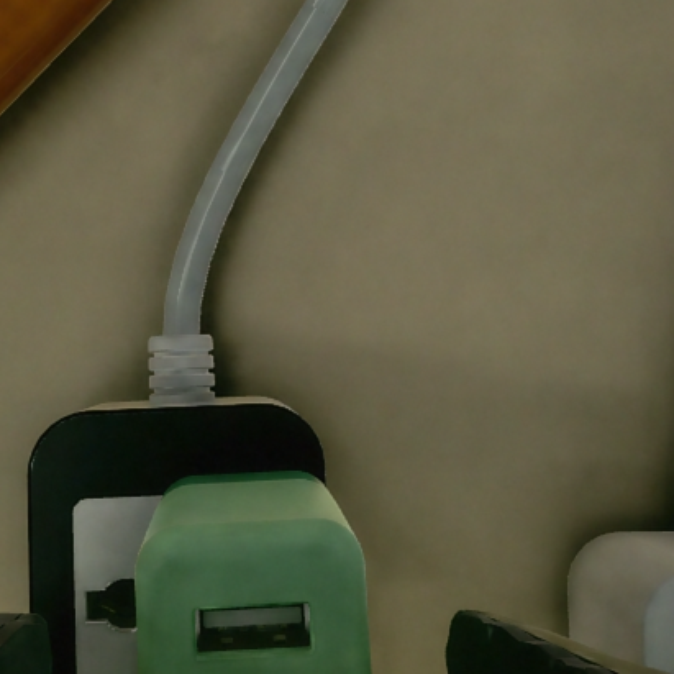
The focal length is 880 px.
| sideways offset of the spot at column 455, row 417 from fingertips | Right: 43 millimetres. |
| Gripper-view vertical move to the spot at column 660, row 2 | Up. |
| gripper approach offset of the spot at column 455, row 417 | 54 millimetres. |
